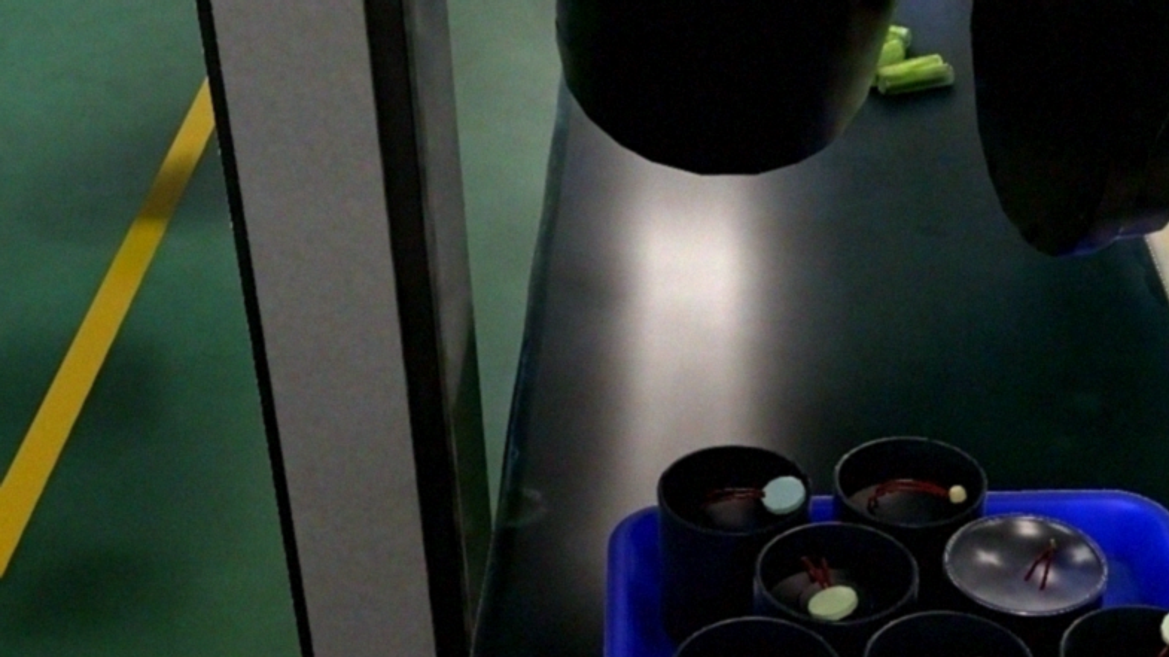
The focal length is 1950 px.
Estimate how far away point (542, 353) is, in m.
1.009
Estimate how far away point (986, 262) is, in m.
1.092
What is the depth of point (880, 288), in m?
1.068
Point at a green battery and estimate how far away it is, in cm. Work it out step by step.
Position in the image: (944, 75)
Opposite edges: (878, 86), (954, 73)
Size in pixels = sqrt((954 - 878)^2 + (86 - 73)^2) = 77 px
Physical size ≈ 5.2 cm
Distance = focal length * physical size / size in pixels = 1950 * 5.2 / 77 = 131.7 cm
